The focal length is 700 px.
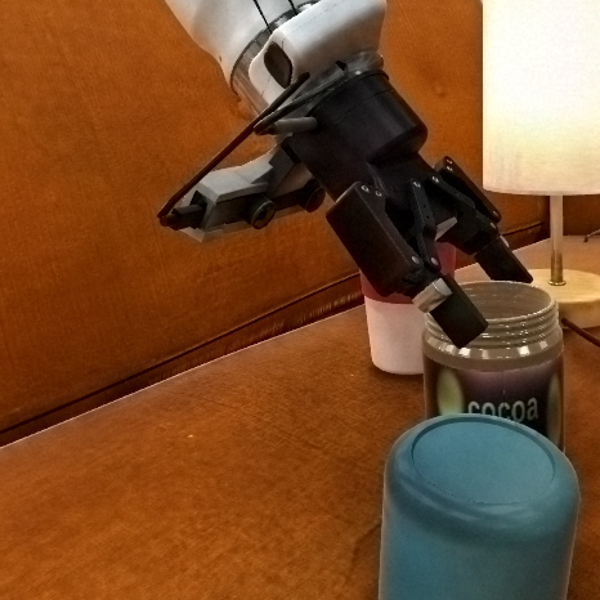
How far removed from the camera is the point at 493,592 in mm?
275

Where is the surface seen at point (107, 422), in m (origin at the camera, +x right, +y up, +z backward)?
(-0.145, -0.091, -0.576)

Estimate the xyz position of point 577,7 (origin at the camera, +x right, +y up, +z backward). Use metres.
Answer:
(0.233, 0.246, -0.541)

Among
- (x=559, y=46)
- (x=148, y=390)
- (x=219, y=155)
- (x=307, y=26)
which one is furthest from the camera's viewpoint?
(x=148, y=390)

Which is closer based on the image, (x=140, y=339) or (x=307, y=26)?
(x=307, y=26)

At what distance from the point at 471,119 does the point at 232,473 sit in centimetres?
69.3

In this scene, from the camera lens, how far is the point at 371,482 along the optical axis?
1.447ft

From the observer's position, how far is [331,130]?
401mm

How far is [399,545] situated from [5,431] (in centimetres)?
41.1

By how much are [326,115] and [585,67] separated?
11.34 inches

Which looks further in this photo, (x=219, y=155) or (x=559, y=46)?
(x=559, y=46)

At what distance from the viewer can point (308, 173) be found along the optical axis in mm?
470

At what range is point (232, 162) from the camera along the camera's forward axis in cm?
70.4

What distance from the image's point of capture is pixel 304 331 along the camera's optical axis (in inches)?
29.04

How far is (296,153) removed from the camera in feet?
1.43

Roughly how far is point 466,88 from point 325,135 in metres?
0.65

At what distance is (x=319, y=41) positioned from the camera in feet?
1.16
